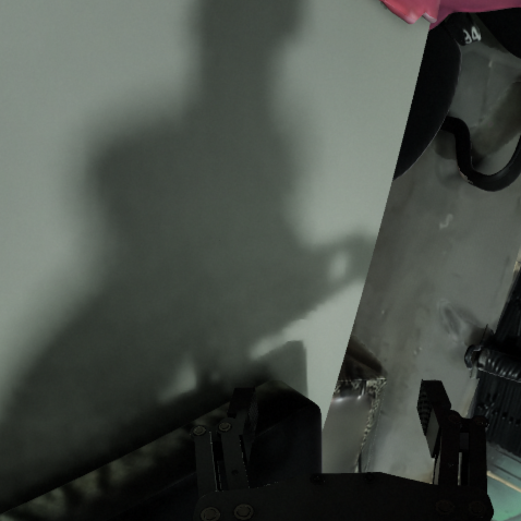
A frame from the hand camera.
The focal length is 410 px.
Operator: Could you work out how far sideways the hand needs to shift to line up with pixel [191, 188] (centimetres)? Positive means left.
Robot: 5.9
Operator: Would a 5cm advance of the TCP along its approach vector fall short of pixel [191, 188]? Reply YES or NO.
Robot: NO
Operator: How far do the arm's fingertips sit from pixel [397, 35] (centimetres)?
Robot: 20.2
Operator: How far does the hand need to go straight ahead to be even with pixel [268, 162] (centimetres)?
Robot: 4.6
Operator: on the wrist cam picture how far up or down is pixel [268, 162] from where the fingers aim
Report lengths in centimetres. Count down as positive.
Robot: -9.1
